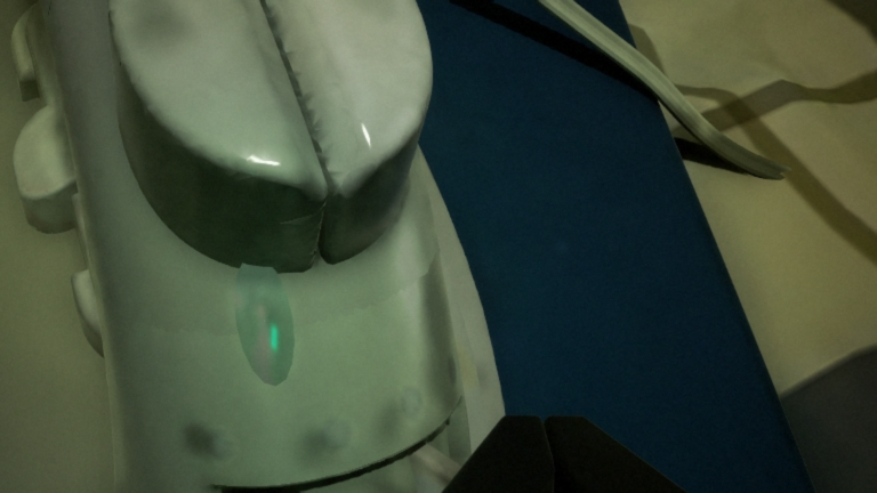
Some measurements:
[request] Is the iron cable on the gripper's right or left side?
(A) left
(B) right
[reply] (B)
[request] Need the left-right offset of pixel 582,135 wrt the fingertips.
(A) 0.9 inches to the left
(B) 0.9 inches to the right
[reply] (B)
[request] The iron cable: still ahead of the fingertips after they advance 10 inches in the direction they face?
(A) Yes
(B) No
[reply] (B)
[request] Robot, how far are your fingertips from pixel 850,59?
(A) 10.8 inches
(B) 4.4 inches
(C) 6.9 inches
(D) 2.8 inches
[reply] (A)
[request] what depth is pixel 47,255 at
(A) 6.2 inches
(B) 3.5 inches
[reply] (A)
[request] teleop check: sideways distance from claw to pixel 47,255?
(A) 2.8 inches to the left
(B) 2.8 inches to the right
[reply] (A)
